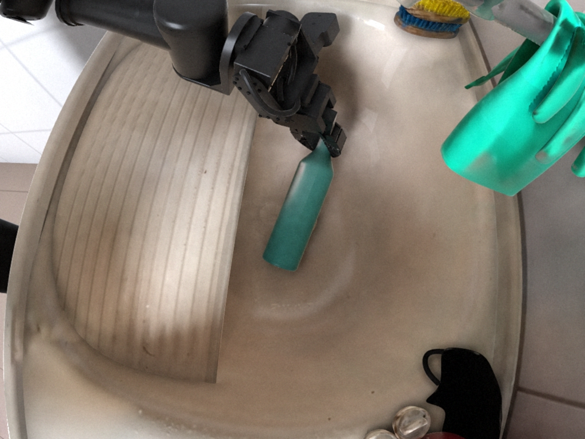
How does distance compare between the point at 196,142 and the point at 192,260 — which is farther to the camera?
the point at 196,142

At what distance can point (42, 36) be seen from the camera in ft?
1.481

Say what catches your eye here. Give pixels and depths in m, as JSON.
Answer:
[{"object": "clear rounded knob", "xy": [403, 423], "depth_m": 0.223}, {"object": "black cloth", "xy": [467, 376], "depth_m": 0.233}, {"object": "green rubber glove", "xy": [575, 60], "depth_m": 0.089}, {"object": "green bottle", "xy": [307, 185], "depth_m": 0.465}, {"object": "blue bristled brush", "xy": [440, 30], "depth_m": 0.354}]

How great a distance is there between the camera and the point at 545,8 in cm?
9.5

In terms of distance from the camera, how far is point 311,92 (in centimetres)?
33.1

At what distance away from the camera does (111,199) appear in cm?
32.3

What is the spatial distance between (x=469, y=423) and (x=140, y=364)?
1.237ft

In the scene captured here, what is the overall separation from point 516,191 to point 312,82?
0.258 metres

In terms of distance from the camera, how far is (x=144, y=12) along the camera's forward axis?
0.220 meters

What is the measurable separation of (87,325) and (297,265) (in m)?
0.331

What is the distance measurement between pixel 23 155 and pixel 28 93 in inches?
35.14

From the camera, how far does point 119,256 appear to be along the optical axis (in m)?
0.310

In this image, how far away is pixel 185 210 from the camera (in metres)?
0.350

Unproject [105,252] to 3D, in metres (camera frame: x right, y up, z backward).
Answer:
(-0.228, -0.041, -0.306)

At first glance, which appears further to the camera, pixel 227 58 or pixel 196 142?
pixel 196 142

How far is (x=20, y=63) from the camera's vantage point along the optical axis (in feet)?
1.717

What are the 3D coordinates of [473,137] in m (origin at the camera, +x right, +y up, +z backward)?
(0.130, 0.059, -0.176)

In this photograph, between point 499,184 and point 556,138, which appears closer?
point 556,138
